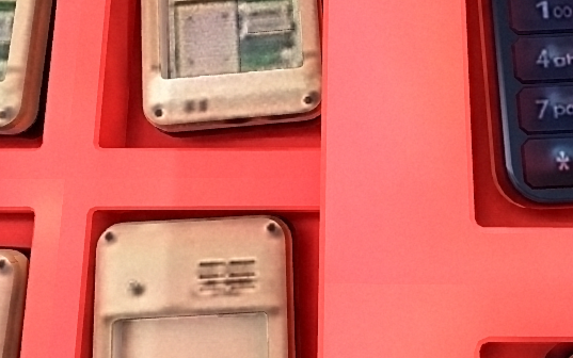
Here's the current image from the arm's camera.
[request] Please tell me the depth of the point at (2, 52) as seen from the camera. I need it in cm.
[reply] 15.6 centimeters
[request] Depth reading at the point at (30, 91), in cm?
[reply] 15.1 centimeters
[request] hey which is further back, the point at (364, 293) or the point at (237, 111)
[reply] the point at (237, 111)
